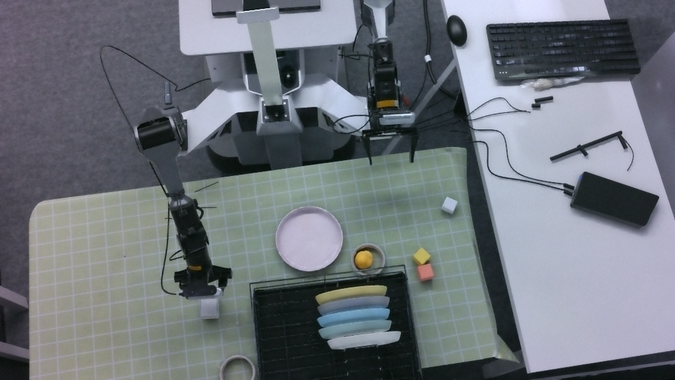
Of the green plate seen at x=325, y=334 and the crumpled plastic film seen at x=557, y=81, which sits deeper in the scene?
the crumpled plastic film
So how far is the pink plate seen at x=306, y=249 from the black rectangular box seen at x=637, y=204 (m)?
Somewhere around 0.92 metres.
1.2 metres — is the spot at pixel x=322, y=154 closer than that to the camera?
No
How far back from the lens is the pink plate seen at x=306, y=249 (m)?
It's about 1.89 metres away.
